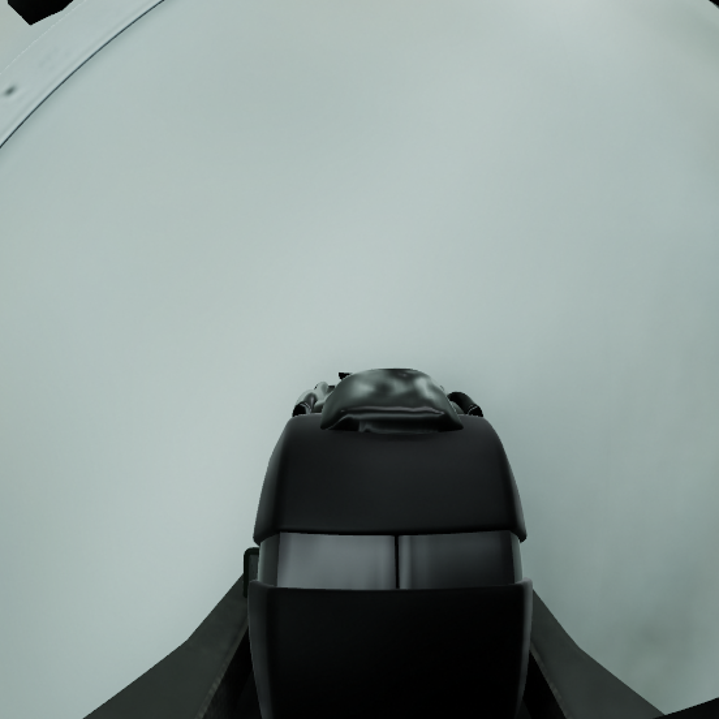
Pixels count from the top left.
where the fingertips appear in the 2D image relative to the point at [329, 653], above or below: Above.
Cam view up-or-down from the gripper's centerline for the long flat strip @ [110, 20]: Up.
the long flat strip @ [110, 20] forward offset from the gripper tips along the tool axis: 21 cm.
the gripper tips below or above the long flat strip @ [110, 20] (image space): Below.
